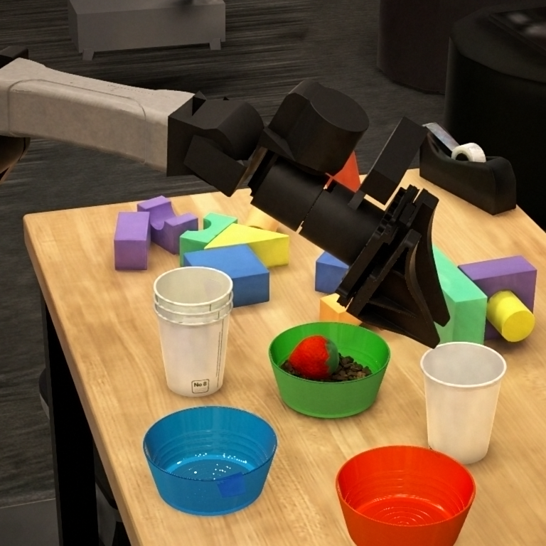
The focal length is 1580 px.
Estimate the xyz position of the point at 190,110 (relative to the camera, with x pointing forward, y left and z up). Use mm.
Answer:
(1386, 72, 143)

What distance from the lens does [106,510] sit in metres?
2.25

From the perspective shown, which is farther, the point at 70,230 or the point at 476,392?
the point at 70,230

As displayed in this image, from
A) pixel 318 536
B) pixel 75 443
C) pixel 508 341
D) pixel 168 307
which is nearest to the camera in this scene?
pixel 318 536

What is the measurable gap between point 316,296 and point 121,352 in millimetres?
241

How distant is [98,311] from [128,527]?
1.200 ft

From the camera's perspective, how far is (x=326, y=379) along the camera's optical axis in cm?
155.8

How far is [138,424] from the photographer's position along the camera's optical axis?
1.52 meters

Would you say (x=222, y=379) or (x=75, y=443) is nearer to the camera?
(x=222, y=379)

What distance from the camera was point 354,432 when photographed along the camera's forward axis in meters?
1.51

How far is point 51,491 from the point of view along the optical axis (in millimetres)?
3093

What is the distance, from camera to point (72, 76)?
1.41 meters

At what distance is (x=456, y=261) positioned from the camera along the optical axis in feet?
6.00

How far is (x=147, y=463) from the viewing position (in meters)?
1.46

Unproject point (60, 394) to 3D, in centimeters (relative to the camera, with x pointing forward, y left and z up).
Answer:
(199.6, 26.9, -15.4)

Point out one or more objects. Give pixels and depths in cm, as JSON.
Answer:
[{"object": "green bowl", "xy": [293, 395], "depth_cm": 152.2}, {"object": "orange bowl", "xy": [374, 481], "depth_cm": 140.1}, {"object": "blue bowl", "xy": [207, 441], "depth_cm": 146.4}, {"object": "white cup", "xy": [201, 365], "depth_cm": 154.2}]

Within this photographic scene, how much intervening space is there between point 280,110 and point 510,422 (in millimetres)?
415

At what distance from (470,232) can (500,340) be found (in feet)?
0.86
